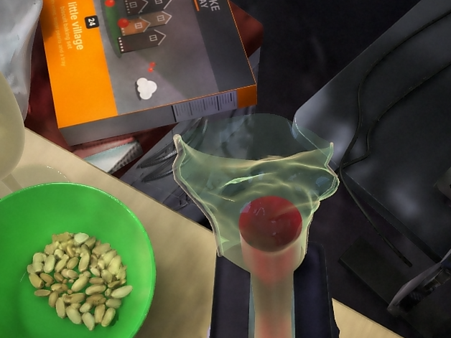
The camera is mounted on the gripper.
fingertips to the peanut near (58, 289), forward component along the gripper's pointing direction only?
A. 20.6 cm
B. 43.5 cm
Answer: A. 20.6 cm
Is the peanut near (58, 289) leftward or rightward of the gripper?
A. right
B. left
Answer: B. left
